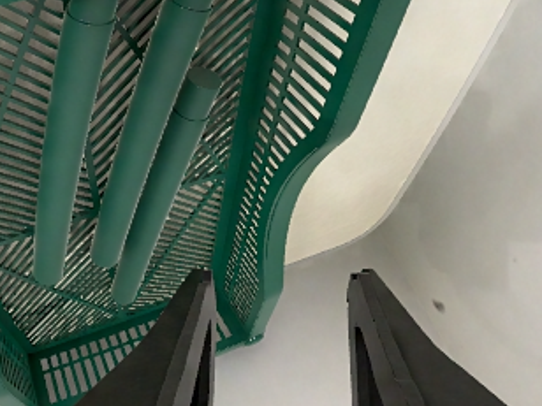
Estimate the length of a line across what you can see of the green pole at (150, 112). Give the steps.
Physical span ≈ 2.0 cm
Endpoints: (128, 104), (168, 119)
Span in pixels = √((168 - 128)² + (119 - 104)²) = 43 px
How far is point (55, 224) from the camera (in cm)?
24.2
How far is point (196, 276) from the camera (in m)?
0.112
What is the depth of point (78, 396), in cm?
39.3
